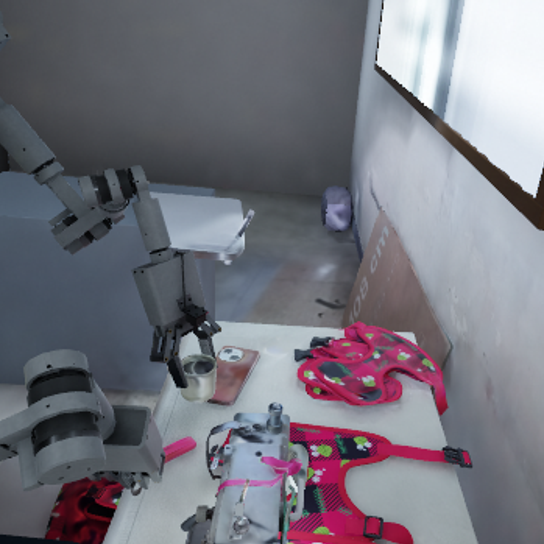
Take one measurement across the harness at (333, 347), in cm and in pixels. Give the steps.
Real size ~ 11.9 cm
Opposite edges: (310, 345), (367, 351)
Size in the image = sqrt((367 - 310)**2 + (351 - 345)**2) = 57 px
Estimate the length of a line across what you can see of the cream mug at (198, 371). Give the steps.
Real size ~ 8.1 cm
Opposite edges: (198, 354), (198, 401)
Size in the image = 401 - 354 = 47 px
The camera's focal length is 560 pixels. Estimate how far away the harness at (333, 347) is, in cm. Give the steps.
Depth = focal length * real size / size in the image = 560 * 11.9 / 57 = 116.9 cm
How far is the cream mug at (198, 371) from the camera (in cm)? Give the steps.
Depth = focal length * real size / size in the image = 560 * 8.1 / 47 = 96.5 cm
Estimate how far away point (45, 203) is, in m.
1.951
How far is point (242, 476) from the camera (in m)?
0.550
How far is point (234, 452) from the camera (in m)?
0.577
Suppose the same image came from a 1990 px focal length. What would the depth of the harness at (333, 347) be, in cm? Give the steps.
Depth = focal length * real size / size in the image = 1990 * 11.9 / 57 = 415.5 cm
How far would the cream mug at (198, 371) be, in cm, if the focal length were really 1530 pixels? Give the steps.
Depth = focal length * real size / size in the image = 1530 * 8.1 / 47 = 263.7 cm
